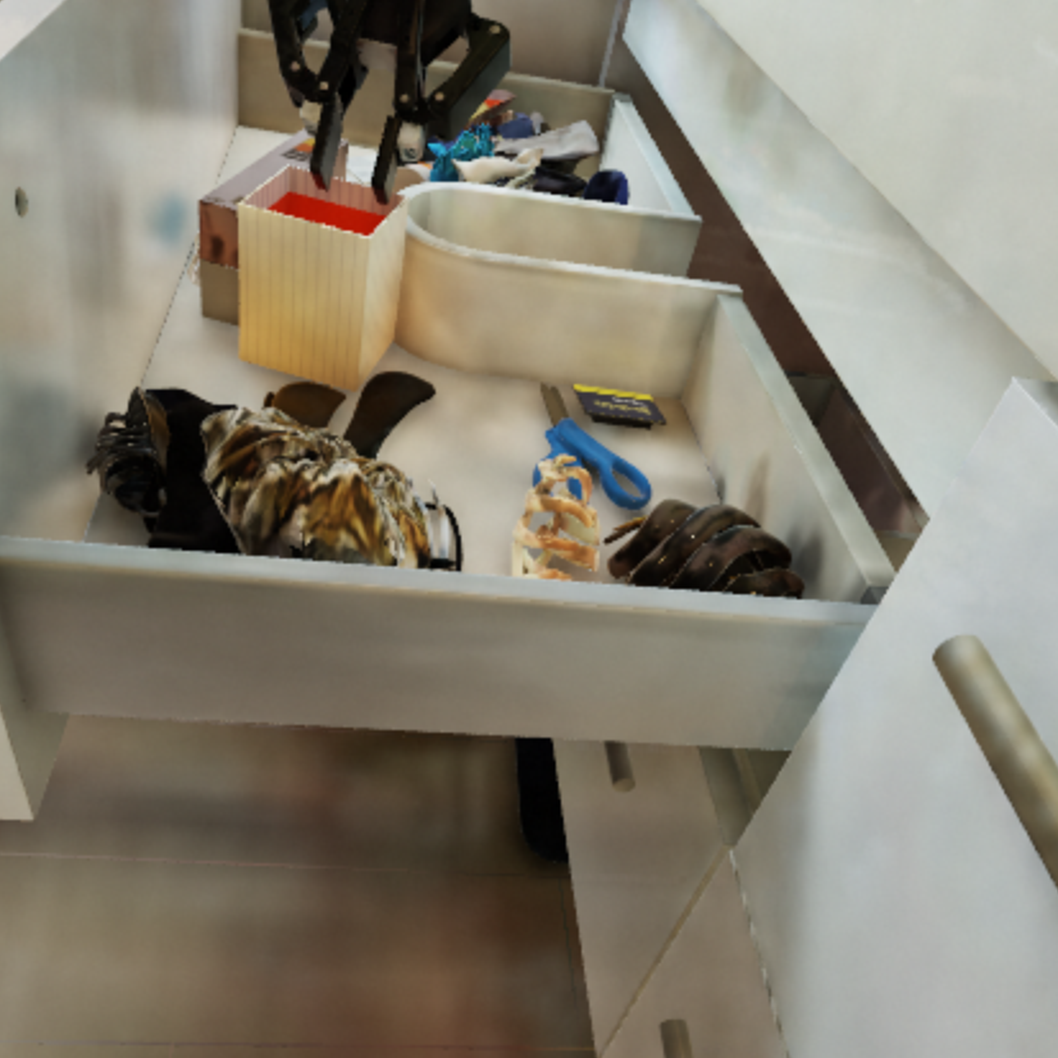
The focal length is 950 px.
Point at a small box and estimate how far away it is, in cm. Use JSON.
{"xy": [329, 267], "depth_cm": 50.5}
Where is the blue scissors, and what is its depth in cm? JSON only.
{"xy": [603, 457], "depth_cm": 53.0}
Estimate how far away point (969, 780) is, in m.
0.268
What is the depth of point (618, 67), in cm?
83.7
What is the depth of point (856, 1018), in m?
0.316
